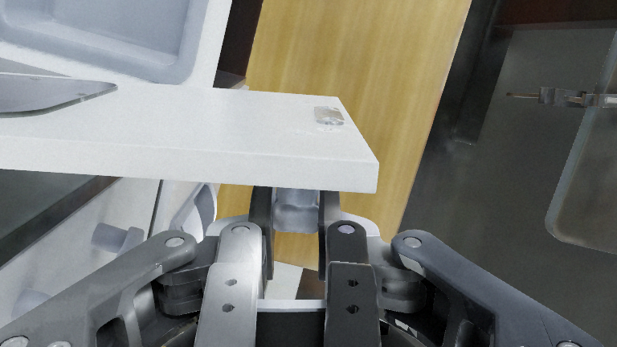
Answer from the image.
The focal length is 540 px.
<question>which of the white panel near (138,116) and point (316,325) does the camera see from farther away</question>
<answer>white panel near (138,116)</answer>
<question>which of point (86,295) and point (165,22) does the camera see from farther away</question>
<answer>point (165,22)</answer>
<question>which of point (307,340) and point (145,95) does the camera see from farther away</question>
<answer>point (145,95)</answer>
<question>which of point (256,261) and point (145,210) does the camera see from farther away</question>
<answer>point (145,210)</answer>
